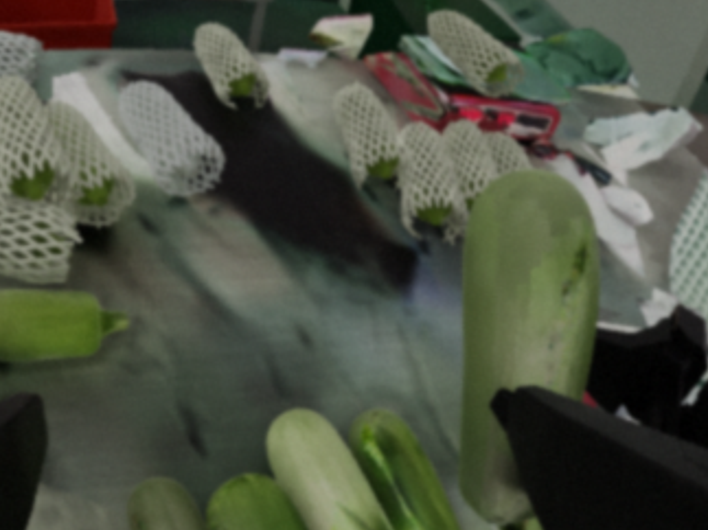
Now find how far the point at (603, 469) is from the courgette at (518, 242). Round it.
7 inches
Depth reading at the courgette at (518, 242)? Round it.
10 inches
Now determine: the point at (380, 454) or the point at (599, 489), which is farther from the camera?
The point at (380, 454)
